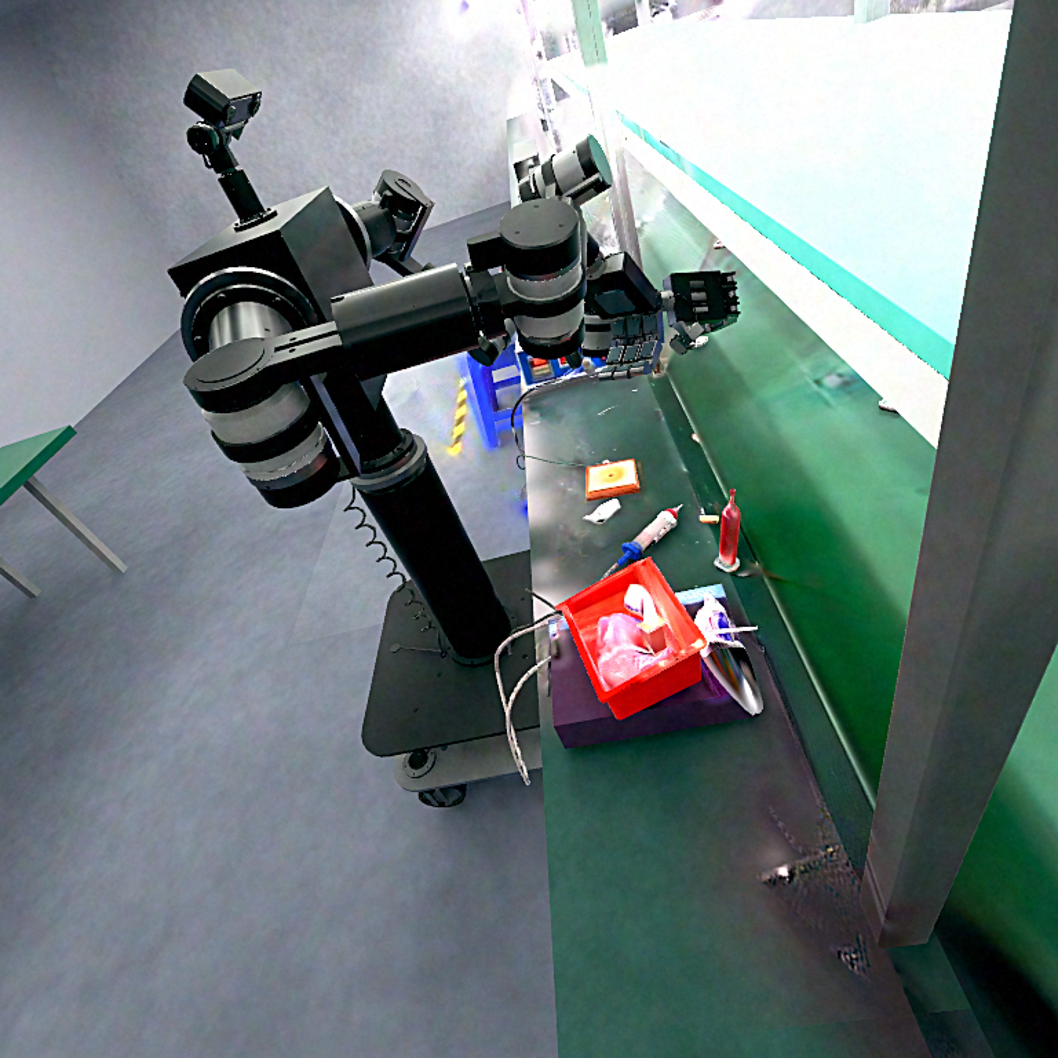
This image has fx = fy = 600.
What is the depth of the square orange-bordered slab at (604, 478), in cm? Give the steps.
True size ~ 10.1 cm
Opposite edges: (585, 482), (636, 473)
Size in the image = sqrt((636 - 585)**2 + (482 - 473)**2) = 52 px
Depth = focal length * true size / size in the image = 600 * 10.1 / 52 = 116.5 cm
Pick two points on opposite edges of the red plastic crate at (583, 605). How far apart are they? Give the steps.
True size ~ 14.0 cm
Opposite edges: (584, 663), (687, 612)
Size in the image = sqrt((687 - 584)**2 + (663 - 612)**2) = 115 px
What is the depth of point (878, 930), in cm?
54.5
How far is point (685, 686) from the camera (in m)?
0.737
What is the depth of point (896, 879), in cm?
45.3
